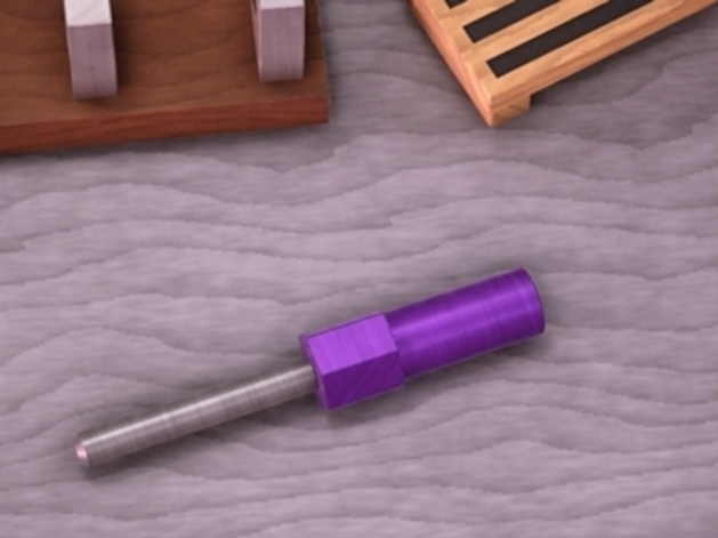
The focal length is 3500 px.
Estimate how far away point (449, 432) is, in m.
0.593
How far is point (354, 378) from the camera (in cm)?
58.5
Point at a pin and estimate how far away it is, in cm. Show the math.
Pixel: (353, 351)
Endpoints: (75, 452), (539, 297)
Span in the image = sqrt((539 - 75)**2 + (452 - 297)**2) = 489 px
Real span ~ 8.2 cm
Depth = focal length * real span / span in the image = 3500 * 8.2 / 489 = 58.7 cm
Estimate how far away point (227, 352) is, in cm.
59.8
